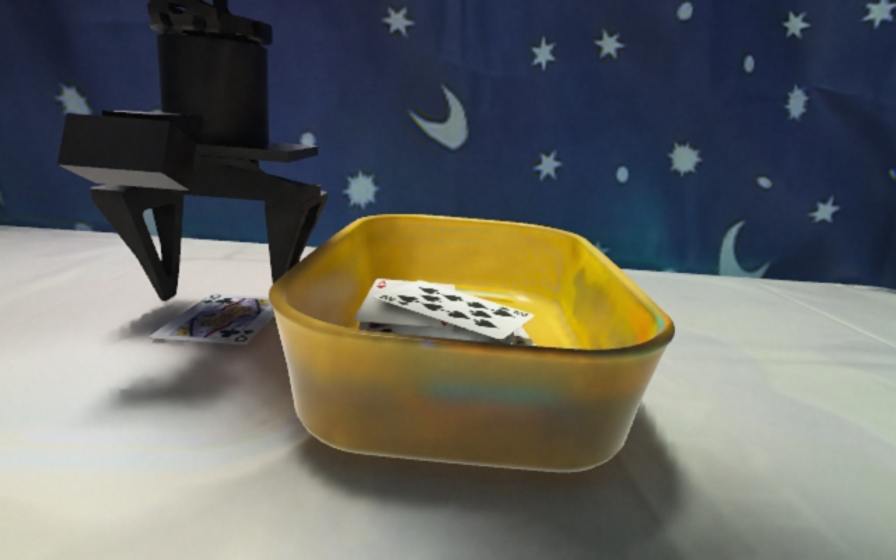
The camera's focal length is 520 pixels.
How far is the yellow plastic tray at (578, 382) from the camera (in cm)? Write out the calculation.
True size ≈ 13.8 cm
Edges: (277, 323), (660, 358)
Apparent size = √((660 − 277)² + (358 − 323)²) = 385 px
Depth = focal length × true size / apparent size = 520 × 13.8 / 385 = 18.6 cm
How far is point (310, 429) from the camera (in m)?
0.207
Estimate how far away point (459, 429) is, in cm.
19.1
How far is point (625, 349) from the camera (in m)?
0.176
